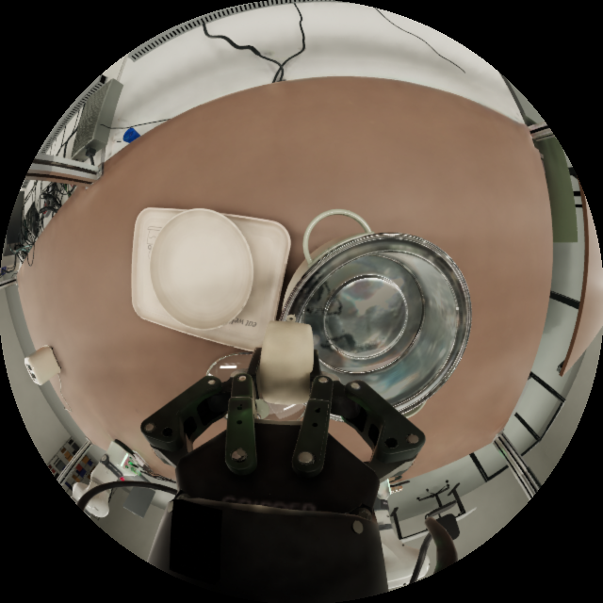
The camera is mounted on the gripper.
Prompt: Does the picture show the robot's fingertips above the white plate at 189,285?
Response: No.

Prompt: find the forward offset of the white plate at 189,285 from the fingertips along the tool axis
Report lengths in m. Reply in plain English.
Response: Ignoring sideways offset, the white plate at 189,285 is ahead of the fingertips along the gripper's pointing direction by 0.179 m.

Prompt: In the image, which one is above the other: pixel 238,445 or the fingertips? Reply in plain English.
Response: In the image, the fingertips are above pixel 238,445.

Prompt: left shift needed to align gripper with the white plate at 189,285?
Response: Yes.

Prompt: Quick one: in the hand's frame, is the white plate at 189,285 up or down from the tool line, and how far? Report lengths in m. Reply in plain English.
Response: The up/down offset of the white plate at 189,285 from the tool axis, in the gripper frame, is 0.026 m up.

